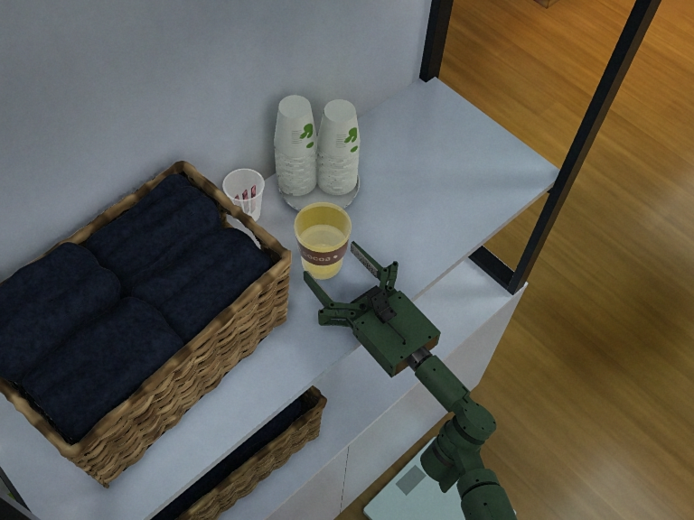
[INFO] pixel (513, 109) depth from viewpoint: 280 cm.
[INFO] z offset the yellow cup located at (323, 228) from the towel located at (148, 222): 17 cm.
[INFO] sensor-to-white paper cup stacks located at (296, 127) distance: 114 cm.
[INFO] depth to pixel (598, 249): 246 cm.
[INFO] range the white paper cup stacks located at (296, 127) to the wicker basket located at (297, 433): 55 cm.
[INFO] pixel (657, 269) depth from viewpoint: 243 cm.
